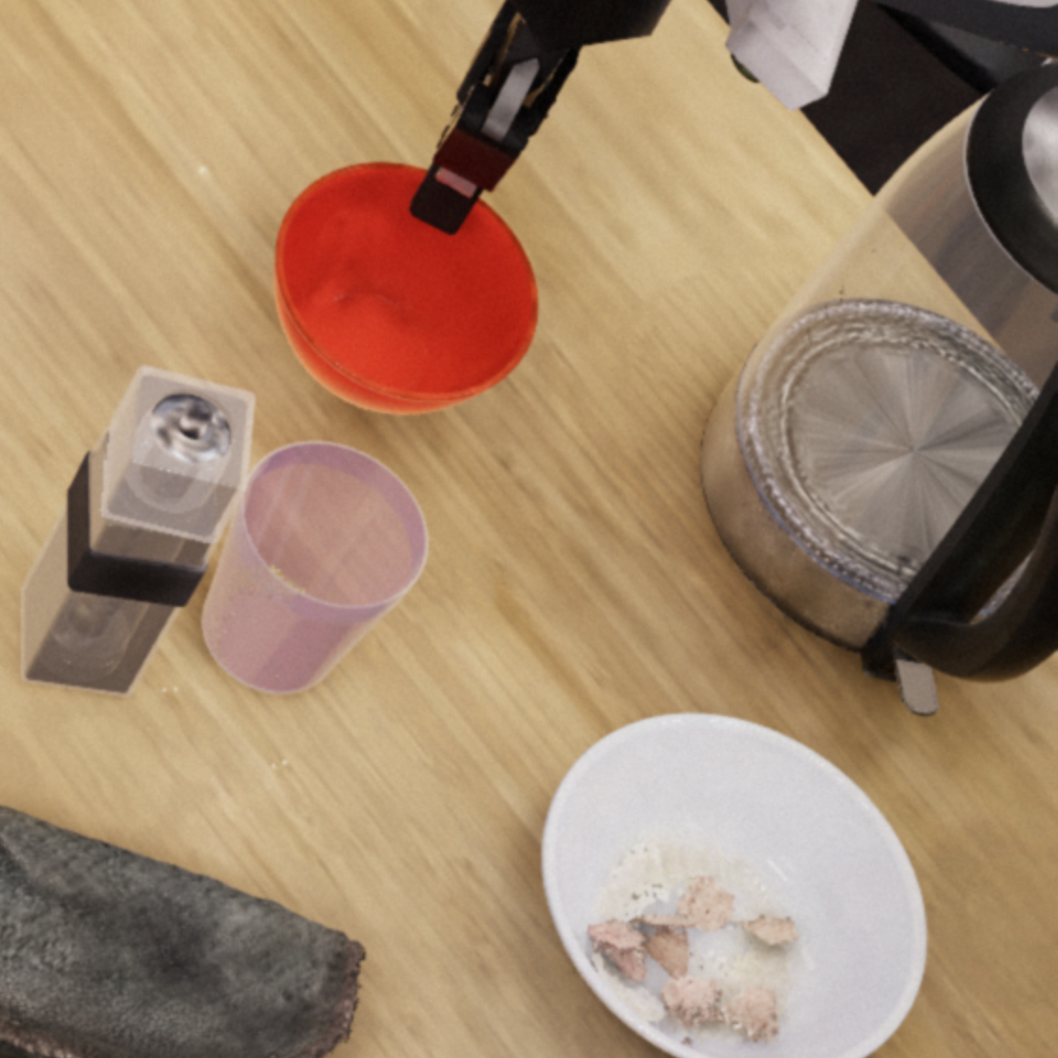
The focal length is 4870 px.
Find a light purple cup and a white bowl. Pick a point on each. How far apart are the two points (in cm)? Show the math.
Light purple cup: pixel (354, 498), depth ≈ 188.0 cm
White bowl: pixel (647, 793), depth ≈ 189.4 cm
Gap across the image ≈ 16.2 cm
Depth gap = 189.4 − 188.0 = 1.4 cm
Total distance = √(gap across the image² + depth gap²) = √(16.2² + 1.4²) = 16.3 cm
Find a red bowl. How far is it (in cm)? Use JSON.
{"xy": [418, 337], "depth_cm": 196.9}
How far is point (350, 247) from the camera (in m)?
1.963
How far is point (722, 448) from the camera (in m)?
2.003
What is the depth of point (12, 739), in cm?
184.0
